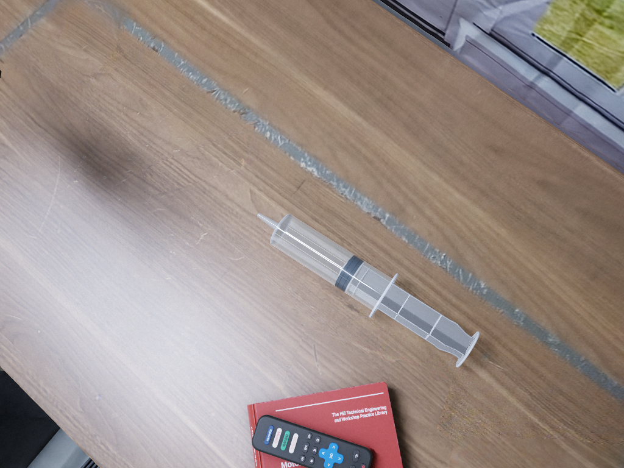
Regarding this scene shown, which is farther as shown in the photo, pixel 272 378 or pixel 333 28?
pixel 333 28

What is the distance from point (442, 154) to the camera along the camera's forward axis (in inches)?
31.36

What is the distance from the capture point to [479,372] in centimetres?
71.7

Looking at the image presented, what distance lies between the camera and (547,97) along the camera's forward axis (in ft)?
2.53

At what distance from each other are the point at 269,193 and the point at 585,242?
1.396 ft

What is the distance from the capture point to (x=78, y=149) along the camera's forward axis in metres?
0.82

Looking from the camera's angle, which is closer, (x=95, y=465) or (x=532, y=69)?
(x=532, y=69)

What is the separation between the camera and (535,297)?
74.0 centimetres

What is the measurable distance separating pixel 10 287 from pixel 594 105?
79.1 centimetres

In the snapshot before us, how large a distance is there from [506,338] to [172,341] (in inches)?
16.77

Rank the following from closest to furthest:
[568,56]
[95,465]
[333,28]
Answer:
[568,56] → [333,28] → [95,465]

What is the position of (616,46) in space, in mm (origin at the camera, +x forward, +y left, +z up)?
(622, -329, 202)

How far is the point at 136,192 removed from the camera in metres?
0.80

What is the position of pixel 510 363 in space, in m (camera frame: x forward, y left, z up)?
(0.719, -0.248, -0.162)

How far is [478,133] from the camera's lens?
0.80 meters

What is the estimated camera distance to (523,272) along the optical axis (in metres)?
0.75

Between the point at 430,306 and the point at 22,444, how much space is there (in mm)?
829

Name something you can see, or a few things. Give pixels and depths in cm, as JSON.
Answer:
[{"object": "clear syringe", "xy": [384, 298], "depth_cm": 71.1}, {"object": "black tv remote", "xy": [333, 452], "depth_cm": 64.4}]
